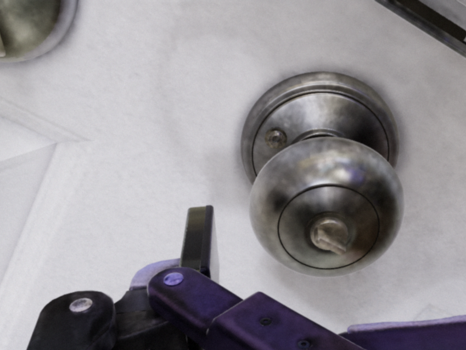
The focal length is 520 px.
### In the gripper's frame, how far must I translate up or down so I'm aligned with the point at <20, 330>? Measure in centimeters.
down 10.4

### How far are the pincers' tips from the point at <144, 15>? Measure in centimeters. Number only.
10.5

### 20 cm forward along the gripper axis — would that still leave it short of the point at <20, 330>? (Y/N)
N

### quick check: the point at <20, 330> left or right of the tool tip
left

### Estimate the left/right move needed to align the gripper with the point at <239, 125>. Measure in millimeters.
left 34

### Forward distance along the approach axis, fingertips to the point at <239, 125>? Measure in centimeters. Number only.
5.5

